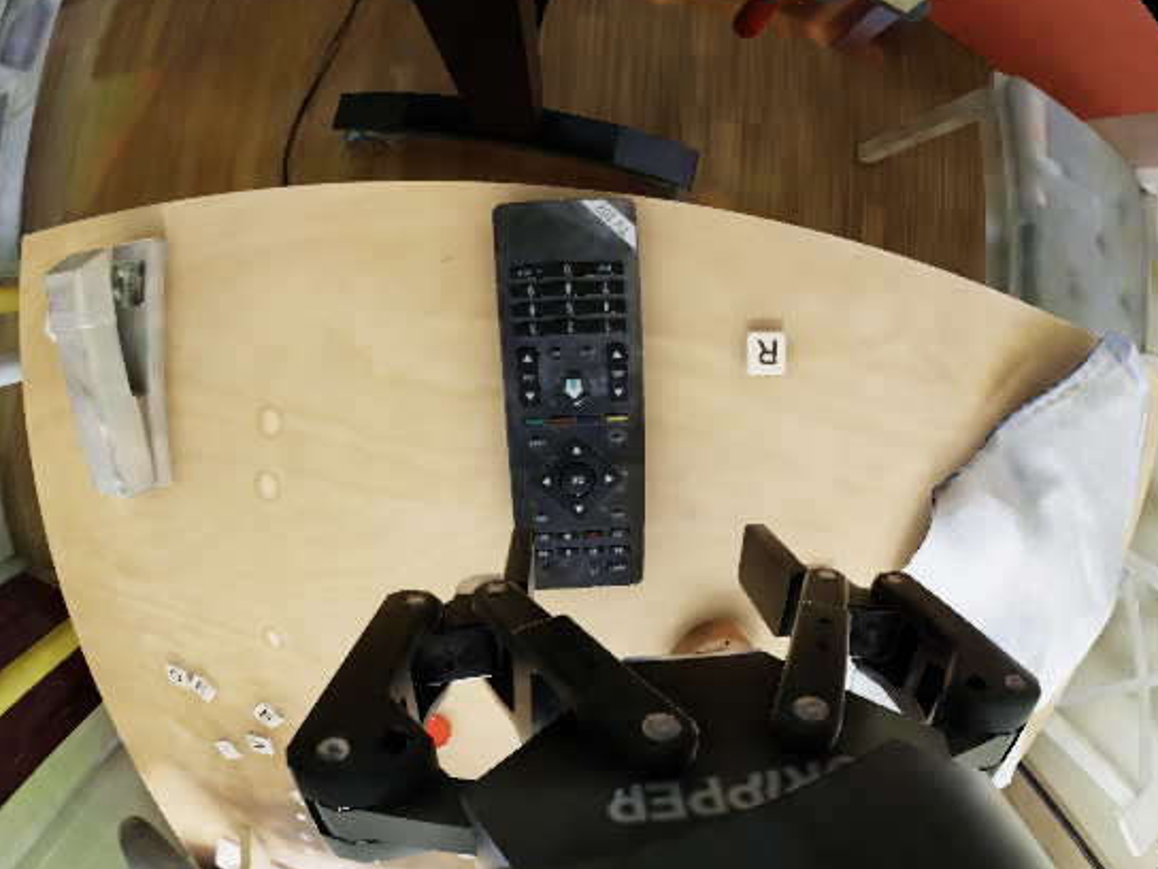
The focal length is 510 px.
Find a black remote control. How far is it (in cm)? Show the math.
Pixel: (550, 299)
Edge pixels: (504, 397), (644, 389)
Size in pixels = sqrt((644 - 504)^2 + (397 - 389)^2) = 140 px
True size: about 5.4 cm
Distance from the camera = focal length * true size / size in pixels = 510 * 5.4 / 140 = 19.7 cm
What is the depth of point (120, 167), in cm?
84.8
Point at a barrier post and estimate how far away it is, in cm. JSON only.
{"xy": [7, 303], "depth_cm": 71.0}
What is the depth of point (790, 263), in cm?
20.2
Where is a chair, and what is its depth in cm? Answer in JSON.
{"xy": [1046, 243], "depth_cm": 40.0}
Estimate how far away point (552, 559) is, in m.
0.21
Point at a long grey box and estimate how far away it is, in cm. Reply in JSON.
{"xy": [126, 439], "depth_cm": 20.2}
